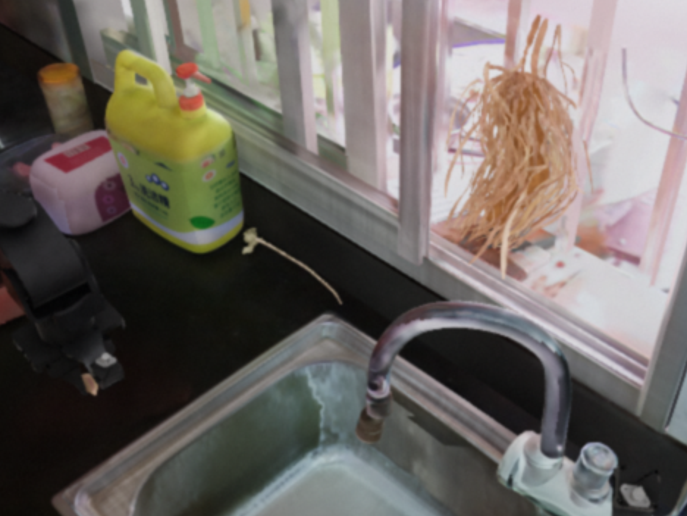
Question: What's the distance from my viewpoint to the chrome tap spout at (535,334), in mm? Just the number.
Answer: 716

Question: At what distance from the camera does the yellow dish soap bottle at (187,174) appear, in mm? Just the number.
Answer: 1141

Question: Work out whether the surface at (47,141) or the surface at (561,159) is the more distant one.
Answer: surface at (47,141)

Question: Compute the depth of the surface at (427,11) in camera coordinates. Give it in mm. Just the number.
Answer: 796

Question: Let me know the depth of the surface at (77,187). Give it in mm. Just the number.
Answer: 1272

